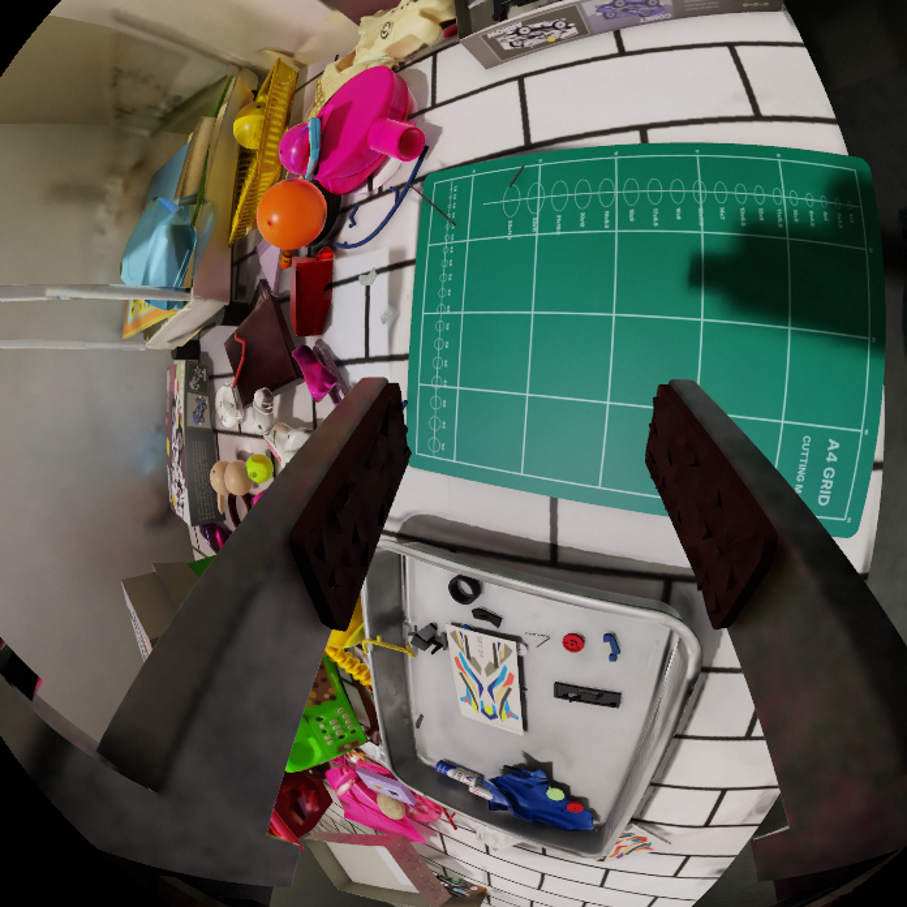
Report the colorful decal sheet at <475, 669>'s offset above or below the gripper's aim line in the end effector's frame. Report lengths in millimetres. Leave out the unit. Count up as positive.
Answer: -275
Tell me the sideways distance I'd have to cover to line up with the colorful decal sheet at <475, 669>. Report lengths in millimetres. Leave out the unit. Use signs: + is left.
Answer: 28
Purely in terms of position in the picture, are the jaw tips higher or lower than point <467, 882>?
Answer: higher
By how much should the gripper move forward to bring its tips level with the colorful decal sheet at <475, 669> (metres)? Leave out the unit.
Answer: 0.092
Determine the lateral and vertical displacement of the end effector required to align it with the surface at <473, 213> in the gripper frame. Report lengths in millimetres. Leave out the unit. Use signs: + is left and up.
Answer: (31, 38)
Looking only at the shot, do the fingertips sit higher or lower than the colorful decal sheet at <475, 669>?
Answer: higher
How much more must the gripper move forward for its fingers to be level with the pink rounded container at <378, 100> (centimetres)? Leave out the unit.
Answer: 26.0
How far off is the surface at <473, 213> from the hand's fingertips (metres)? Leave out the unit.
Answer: 0.230
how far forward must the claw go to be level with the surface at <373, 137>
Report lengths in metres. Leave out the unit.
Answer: 0.244
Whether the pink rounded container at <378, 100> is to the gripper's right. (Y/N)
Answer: N
